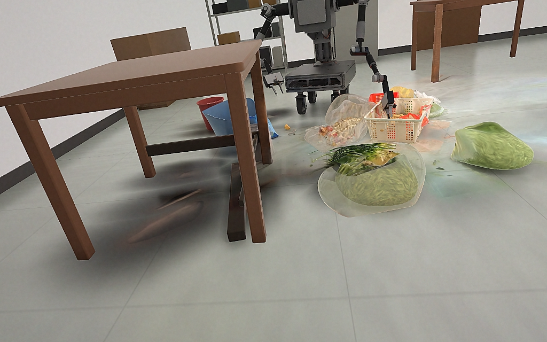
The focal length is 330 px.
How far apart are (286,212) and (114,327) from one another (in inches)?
32.66

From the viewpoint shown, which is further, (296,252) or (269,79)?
(269,79)

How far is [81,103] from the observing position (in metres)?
1.169

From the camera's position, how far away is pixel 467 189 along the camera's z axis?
1525 millimetres

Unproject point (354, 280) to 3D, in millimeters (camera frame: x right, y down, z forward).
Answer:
(280, 380, 1134)

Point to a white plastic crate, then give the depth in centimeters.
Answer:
[398, 123], 205.5 centimeters

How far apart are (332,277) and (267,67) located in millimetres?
1906

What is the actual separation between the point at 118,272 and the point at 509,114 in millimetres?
2585

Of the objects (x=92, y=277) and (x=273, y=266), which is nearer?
(x=273, y=266)

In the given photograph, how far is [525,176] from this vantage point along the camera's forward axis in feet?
5.099

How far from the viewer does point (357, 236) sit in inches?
52.84

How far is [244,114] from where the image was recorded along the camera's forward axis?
3.770 feet

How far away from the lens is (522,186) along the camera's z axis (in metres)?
1.488

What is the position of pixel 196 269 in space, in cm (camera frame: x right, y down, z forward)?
(-30.6, 39.1, 130.6)

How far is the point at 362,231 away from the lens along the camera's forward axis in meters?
1.368

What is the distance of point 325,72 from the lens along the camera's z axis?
2665 mm

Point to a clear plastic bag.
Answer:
[383, 195]

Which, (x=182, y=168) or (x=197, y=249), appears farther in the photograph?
(x=182, y=168)

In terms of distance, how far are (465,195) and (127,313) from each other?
4.850 ft
